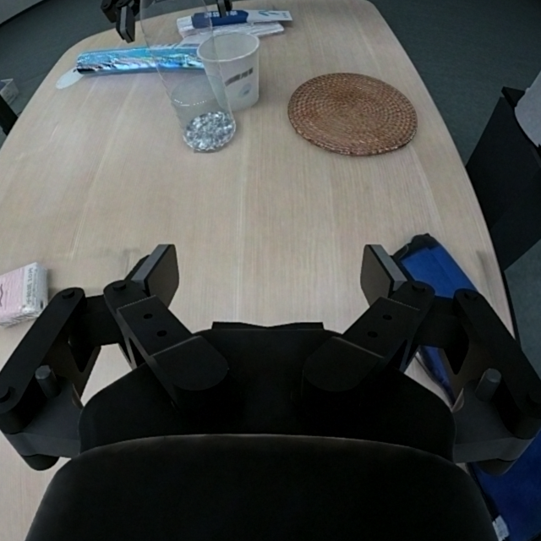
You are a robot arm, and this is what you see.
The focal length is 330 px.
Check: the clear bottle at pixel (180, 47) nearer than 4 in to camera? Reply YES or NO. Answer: NO.
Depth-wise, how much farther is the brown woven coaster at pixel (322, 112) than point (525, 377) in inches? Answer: ~11.2 in.
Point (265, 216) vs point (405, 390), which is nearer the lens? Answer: Point (405, 390).
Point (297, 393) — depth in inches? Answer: ~2.6 in.
